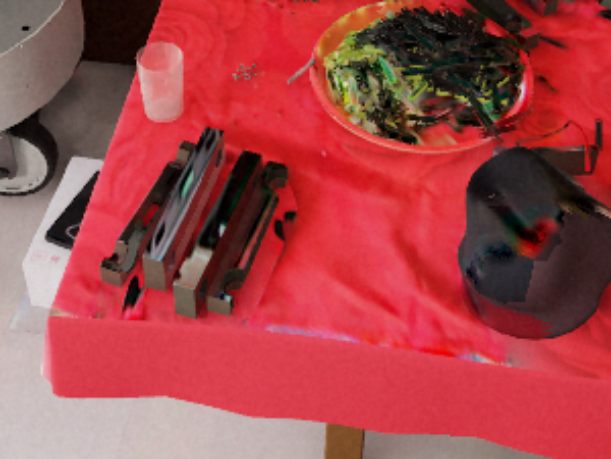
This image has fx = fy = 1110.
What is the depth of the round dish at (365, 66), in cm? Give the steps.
True size ≈ 26.7 cm
Edges: (309, 76), (533, 76)
Apparent size = 533 - 309 = 224 px
Distance = focal length × true size / apparent size = 1110 × 26.7 / 224 = 132.3 cm
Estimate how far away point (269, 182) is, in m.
1.241
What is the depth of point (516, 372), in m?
1.062
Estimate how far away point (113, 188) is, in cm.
124.0
